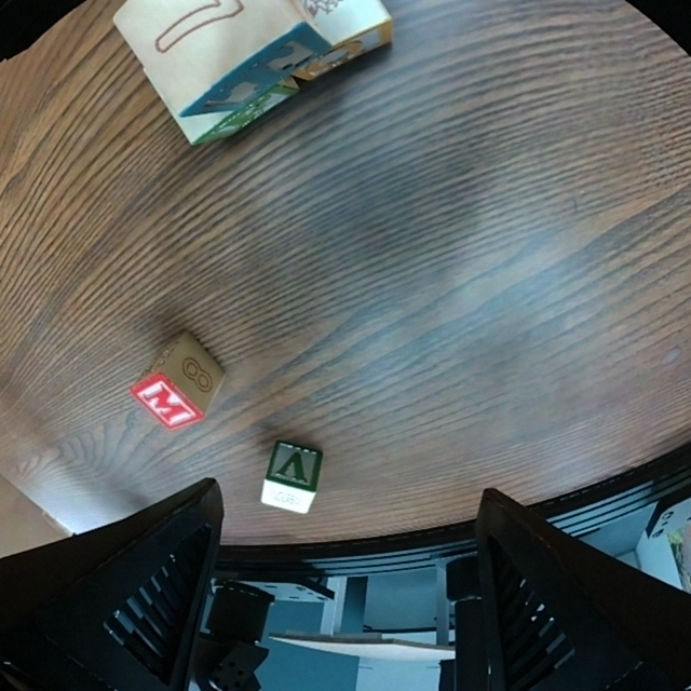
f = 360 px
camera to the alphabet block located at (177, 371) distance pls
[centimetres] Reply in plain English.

About 14.6 cm from the camera.

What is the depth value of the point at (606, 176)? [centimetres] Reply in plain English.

9.6 cm.

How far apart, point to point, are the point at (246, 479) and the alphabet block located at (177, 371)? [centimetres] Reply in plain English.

Somewhere around 12.8 cm.

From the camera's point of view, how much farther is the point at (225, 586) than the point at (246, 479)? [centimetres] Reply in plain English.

The gap is 5.7 cm.

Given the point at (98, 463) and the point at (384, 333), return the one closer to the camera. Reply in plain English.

Closer: the point at (384, 333)

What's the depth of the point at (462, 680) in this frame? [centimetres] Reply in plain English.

I'd estimate 17.1 cm.

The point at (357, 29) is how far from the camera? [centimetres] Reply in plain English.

About 6.1 cm.

